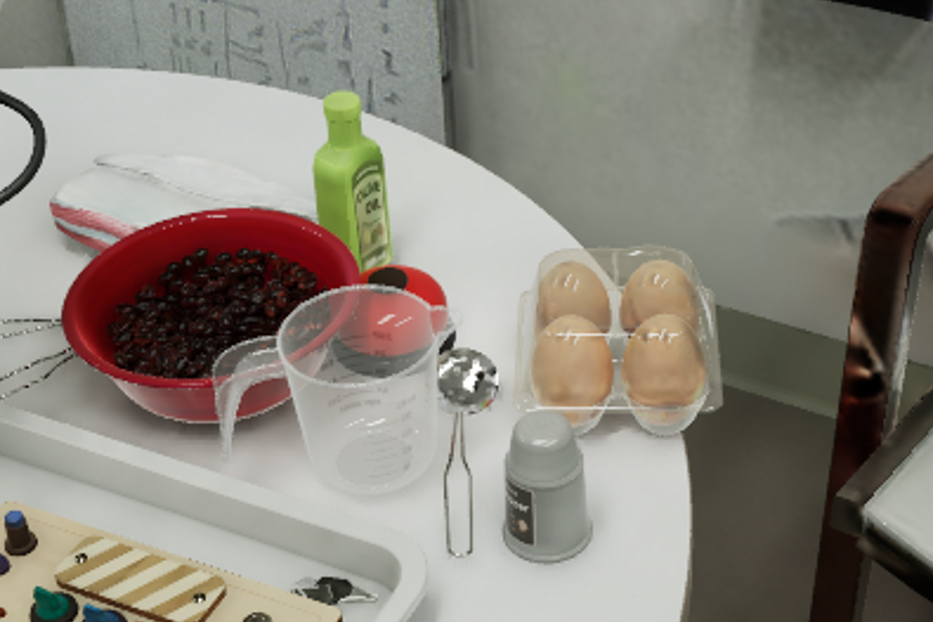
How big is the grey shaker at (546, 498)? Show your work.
Actual span ≈ 7.7 cm
Endpoints: (546, 412), (546, 562)
Span in pixels = 562 - 412 = 150 px
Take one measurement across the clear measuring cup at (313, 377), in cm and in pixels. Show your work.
Actual span ≈ 11.3 cm
Endpoints: (217, 358), (436, 403)
Span in pixels = √((436 - 217)² + (403 - 358)²) = 224 px
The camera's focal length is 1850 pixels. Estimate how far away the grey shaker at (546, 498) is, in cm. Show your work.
Depth = focal length · actual span / span in pixels = 1850 · 7.7 / 150 = 95.0 cm
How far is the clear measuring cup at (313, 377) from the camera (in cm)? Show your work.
Depth = focal length · actual span / span in pixels = 1850 · 11.3 / 224 = 93.3 cm
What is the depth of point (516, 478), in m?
0.891
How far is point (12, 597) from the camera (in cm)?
86.6
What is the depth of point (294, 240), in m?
1.070
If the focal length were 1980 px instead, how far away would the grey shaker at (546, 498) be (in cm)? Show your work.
Depth = focal length · actual span / span in pixels = 1980 · 7.7 / 150 = 101.6 cm
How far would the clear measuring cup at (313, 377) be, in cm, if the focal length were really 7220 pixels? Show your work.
Depth = focal length · actual span / span in pixels = 7220 · 11.3 / 224 = 364.2 cm
